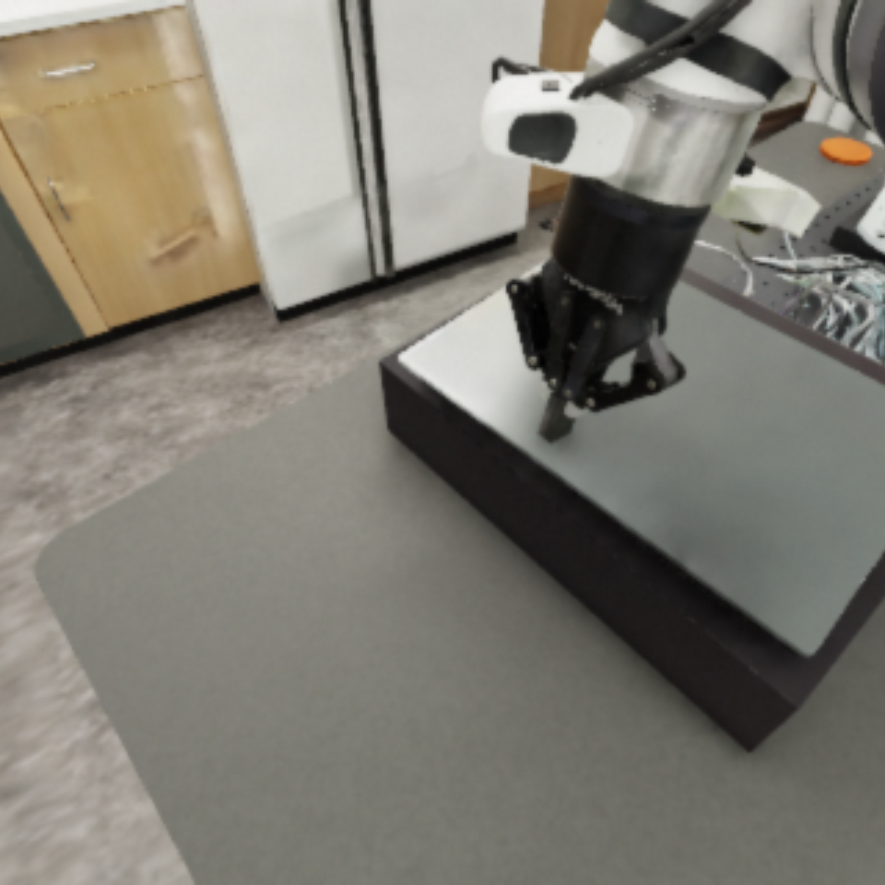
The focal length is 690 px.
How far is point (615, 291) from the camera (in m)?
0.363
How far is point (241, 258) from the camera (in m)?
2.003
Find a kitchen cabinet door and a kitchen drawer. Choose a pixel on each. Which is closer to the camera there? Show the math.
Kitchen cabinet door: pixel (123, 186), depth ≈ 170.8 cm
Kitchen drawer: pixel (125, 56), depth ≈ 152.0 cm
Comparison: 152.0 < 170.8
Closer: kitchen drawer
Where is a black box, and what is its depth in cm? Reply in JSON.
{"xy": [535, 515], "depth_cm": 52.5}
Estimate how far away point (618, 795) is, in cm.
45.9
